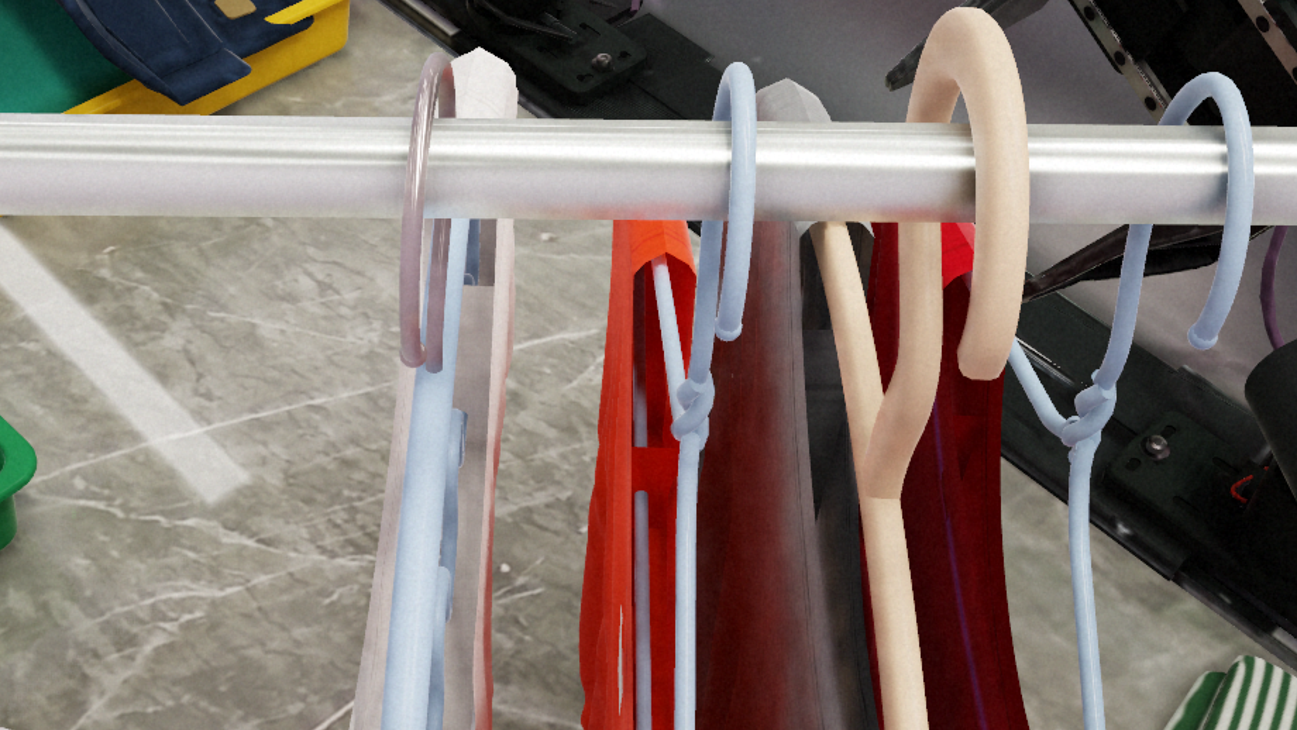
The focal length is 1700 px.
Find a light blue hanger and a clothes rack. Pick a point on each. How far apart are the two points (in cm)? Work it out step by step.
Light blue hanger: pixel (412, 591), depth ≈ 30.1 cm
Clothes rack: pixel (66, 174), depth ≈ 27.5 cm
Gap across the image ≈ 9.0 cm
Depth gap = 30.1 - 27.5 = 2.6 cm
Total distance = √(gap across the image² + depth gap²) = √(9.0² + 2.6²) = 9.4 cm
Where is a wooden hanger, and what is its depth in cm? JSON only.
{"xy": [874, 419], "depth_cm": 36.7}
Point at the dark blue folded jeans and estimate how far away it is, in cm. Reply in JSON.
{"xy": [158, 30], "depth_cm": 105.8}
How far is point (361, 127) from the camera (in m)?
0.28
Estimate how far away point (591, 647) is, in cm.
66.3
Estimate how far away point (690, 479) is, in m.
0.35
